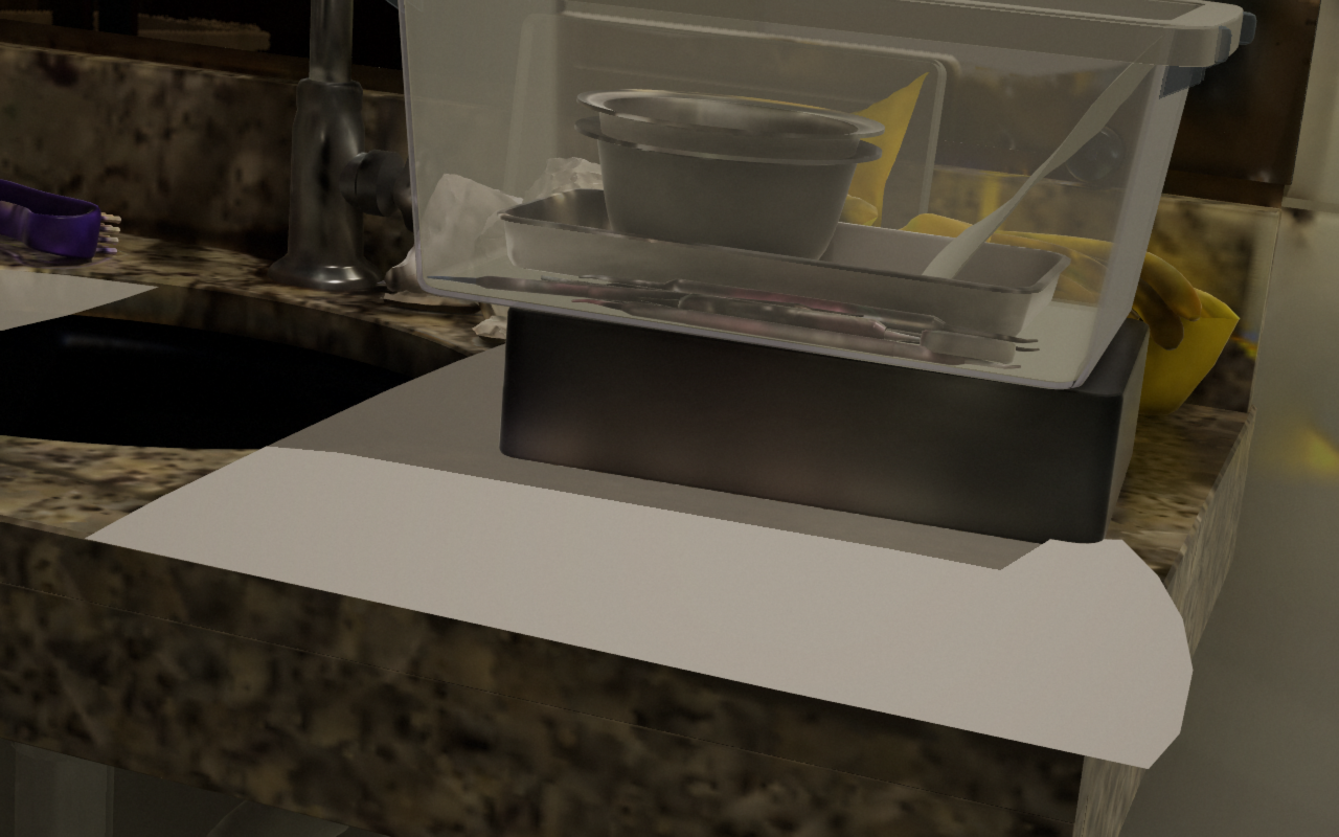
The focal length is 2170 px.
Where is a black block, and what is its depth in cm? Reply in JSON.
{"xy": [846, 428], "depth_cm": 69.9}
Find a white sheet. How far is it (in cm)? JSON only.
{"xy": [416, 546], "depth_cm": 63.3}
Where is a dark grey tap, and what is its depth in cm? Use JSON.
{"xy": [334, 133], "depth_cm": 97.9}
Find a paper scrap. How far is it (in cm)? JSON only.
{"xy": [405, 296], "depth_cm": 95.5}
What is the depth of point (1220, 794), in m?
0.961
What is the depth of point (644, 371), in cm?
71.4
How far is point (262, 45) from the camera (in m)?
1.043
